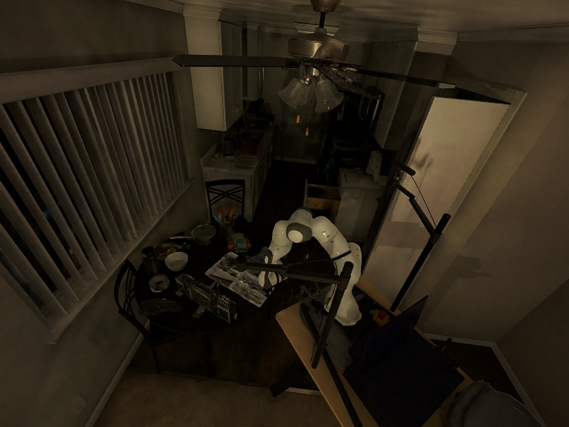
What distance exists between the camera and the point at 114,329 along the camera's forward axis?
1.766 metres

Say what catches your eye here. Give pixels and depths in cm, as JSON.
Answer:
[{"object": "white cutlery tray", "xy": [218, 270], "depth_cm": 186.7}, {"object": "chair", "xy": [160, 332], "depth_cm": 173.4}, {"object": "ceiling fan blades", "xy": [268, 61], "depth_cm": 110.3}, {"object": "dark metal water bottle", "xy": [150, 258], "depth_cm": 166.2}, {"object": "dishwasher cutlery basket", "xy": [218, 309], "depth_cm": 155.3}]

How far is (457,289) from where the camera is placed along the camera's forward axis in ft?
6.433

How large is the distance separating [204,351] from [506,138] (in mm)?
2375

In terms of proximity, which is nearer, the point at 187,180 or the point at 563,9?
the point at 563,9

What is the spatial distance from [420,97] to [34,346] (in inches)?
116.37

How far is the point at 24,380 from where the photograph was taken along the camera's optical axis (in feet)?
3.827

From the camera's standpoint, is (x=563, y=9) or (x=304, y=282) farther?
(x=304, y=282)

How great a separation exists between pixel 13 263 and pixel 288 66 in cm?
155.9

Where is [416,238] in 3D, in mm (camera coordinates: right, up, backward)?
(1127, -211, -2075)

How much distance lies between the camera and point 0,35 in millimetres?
915

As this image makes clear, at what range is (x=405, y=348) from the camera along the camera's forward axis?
45.97 inches

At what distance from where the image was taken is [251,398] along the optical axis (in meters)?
1.845

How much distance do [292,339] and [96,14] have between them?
6.646ft

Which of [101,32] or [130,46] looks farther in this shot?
[130,46]

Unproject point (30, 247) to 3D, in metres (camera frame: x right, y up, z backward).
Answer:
(-1.243, -0.165, -1.190)

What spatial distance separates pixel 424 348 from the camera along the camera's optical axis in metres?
1.172

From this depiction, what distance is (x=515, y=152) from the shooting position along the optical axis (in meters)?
1.393
